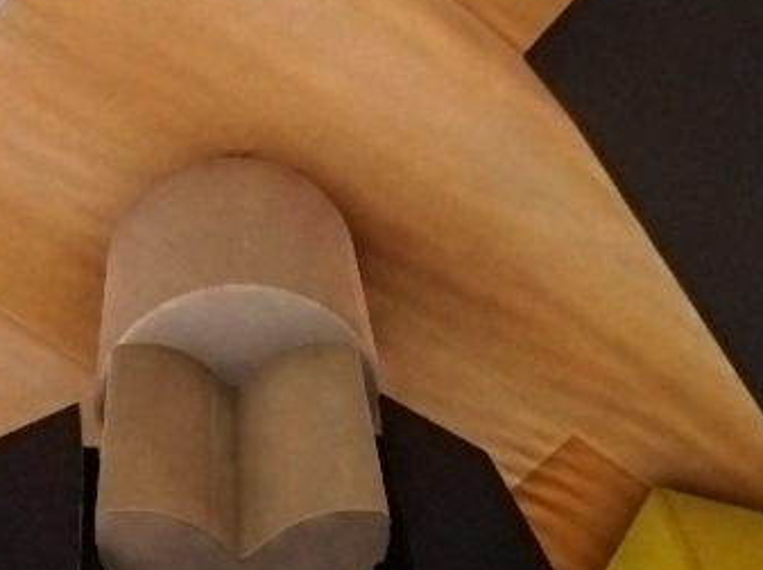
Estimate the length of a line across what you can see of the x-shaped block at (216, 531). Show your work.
Physical size ≈ 2.4 cm
Edges: (95, 531), (388, 531)
Apparent size = 388 - 95 = 293 px
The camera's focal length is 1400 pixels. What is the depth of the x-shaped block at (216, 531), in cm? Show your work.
Depth = focal length × physical size / apparent size = 1400 × 2.4 / 293 = 11.5 cm
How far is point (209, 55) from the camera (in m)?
0.151
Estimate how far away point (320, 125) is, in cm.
15.6
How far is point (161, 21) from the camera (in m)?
0.149
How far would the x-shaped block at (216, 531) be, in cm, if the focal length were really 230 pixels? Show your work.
Depth = focal length × physical size / apparent size = 230 × 2.4 / 293 = 1.9 cm
